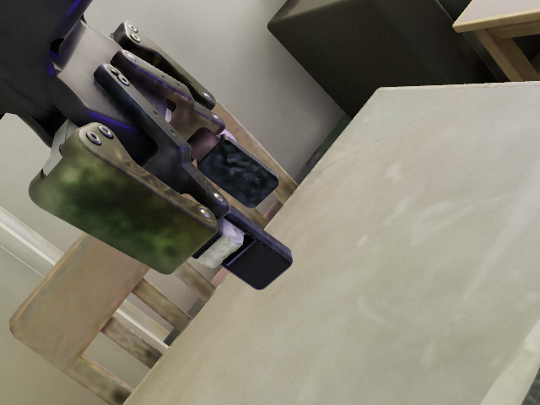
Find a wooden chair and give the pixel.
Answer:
(89, 296)

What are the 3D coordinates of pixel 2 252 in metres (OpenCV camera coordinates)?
(-0.839, 0.157, 2.003)

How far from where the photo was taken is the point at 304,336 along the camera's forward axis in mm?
609

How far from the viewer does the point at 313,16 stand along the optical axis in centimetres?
199.3

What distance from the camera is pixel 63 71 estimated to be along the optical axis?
0.226m

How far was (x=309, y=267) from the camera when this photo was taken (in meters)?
0.685

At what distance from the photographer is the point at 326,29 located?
2.011 m

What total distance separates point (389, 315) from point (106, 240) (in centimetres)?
37.1

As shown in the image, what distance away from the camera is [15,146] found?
6.752ft

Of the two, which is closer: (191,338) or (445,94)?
(445,94)

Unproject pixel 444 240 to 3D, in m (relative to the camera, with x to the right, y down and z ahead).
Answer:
(0.150, 0.033, 0.555)

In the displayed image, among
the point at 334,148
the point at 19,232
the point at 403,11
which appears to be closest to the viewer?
the point at 334,148

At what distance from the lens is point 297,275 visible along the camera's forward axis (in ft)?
2.267

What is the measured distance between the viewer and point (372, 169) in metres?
0.727

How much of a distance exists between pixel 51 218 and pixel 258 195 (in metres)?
1.947

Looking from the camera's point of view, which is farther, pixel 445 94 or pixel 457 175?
pixel 445 94

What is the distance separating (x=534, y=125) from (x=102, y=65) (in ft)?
1.460

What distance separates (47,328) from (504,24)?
1.158 metres
